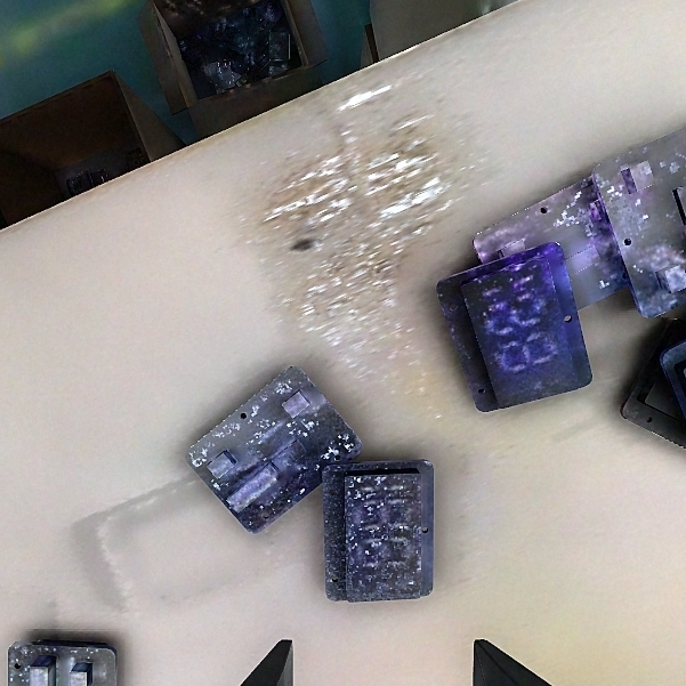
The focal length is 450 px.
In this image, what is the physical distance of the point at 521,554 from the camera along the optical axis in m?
0.14

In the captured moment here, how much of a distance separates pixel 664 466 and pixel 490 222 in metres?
0.09

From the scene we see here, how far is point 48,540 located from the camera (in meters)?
0.14

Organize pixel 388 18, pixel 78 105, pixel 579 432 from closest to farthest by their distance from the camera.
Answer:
1. pixel 579 432
2. pixel 388 18
3. pixel 78 105

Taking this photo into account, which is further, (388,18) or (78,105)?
(78,105)

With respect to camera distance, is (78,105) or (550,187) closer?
(550,187)

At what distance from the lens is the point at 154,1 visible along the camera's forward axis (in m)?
0.66

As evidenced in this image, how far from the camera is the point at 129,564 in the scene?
143mm

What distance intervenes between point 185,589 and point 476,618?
9.4 centimetres

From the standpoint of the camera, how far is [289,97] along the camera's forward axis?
68.0cm

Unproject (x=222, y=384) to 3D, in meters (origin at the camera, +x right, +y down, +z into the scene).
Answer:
(-0.037, 0.013, 0.138)

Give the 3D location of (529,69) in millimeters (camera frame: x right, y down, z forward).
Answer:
(53, -79, 130)

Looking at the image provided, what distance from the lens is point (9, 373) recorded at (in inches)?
5.37

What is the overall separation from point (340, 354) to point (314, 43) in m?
0.69

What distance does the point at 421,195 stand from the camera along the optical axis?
133mm

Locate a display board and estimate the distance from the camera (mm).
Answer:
(251,457), 134 mm

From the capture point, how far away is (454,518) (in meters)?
0.14

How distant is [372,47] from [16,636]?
631 mm
